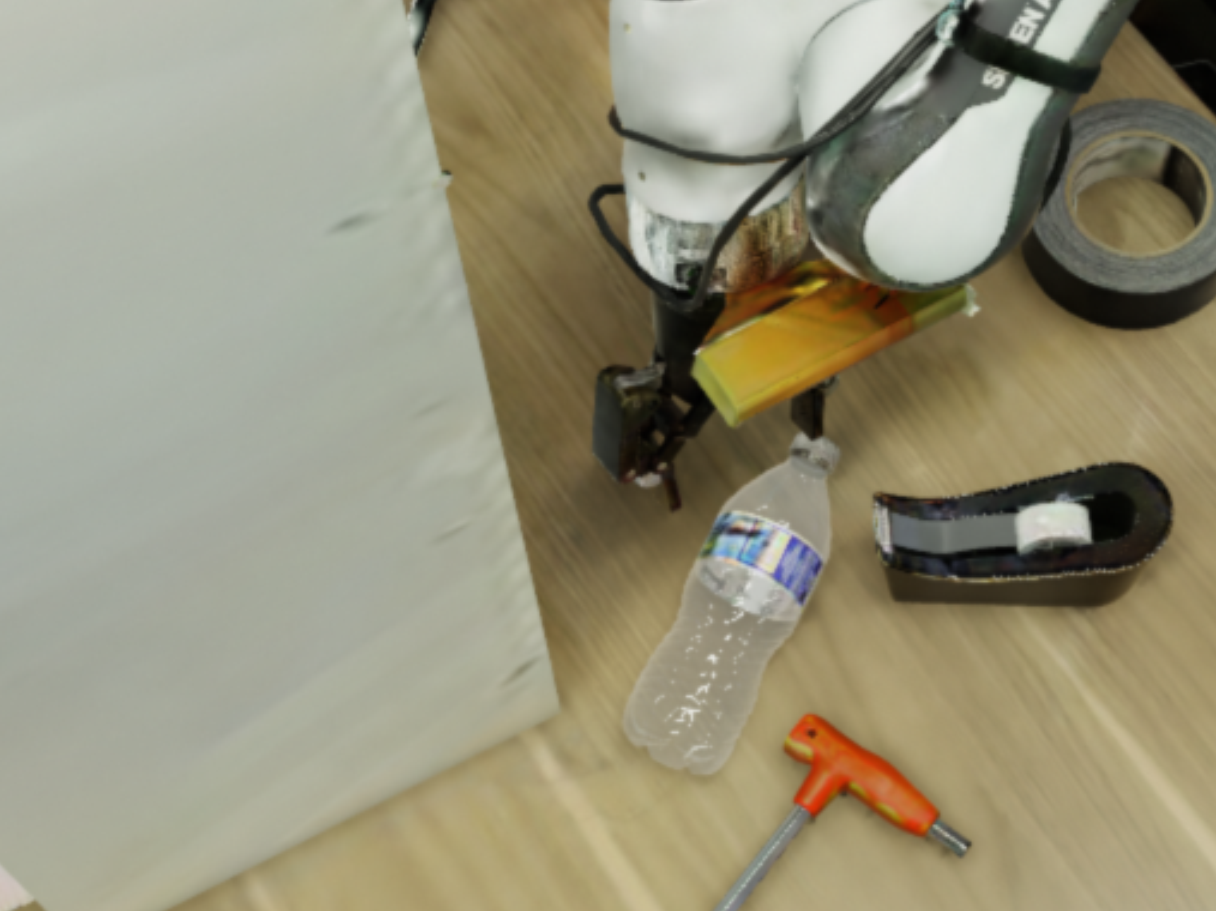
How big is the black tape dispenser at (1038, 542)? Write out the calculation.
Physical size ≈ 15.7 cm
Opposite edges: (880, 563), (1172, 525)
Size in pixels = √((1172 - 880)² + (563 - 525)²) = 294 px
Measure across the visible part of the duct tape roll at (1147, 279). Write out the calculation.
Physical size ≈ 13.6 cm
Opposite edges: (1099, 325), (1185, 108)
Size in pixels = √((1185 - 1099)² + (325 - 108)²) = 233 px
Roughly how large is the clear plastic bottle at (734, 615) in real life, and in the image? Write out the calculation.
Physical size ≈ 19.4 cm
Opposite edges: (661, 762), (815, 453)
Size in pixels = √((815 - 661)² + (762 - 453)²) = 345 px
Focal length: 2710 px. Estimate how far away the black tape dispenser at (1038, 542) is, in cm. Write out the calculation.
Depth = focal length · physical size / size in pixels = 2710 · 15.7 / 294 = 144.7 cm
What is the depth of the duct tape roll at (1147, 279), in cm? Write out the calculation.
Depth = focal length · physical size / size in pixels = 2710 · 13.6 / 233 = 158.2 cm
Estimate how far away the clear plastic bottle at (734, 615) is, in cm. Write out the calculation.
Depth = focal length · physical size / size in pixels = 2710 · 19.4 / 345 = 152.4 cm
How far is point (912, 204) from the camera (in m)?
1.154
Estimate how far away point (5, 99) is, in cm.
80.4
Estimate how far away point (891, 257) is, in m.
1.172
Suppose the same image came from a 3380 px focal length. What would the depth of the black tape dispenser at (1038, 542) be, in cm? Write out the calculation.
Depth = focal length · physical size / size in pixels = 3380 · 15.7 / 294 = 180.5 cm
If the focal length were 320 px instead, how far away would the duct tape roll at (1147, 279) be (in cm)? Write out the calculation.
Depth = focal length · physical size / size in pixels = 320 · 13.6 / 233 = 18.7 cm
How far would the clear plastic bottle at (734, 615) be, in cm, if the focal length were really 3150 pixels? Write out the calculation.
Depth = focal length · physical size / size in pixels = 3150 · 19.4 / 345 = 177.1 cm
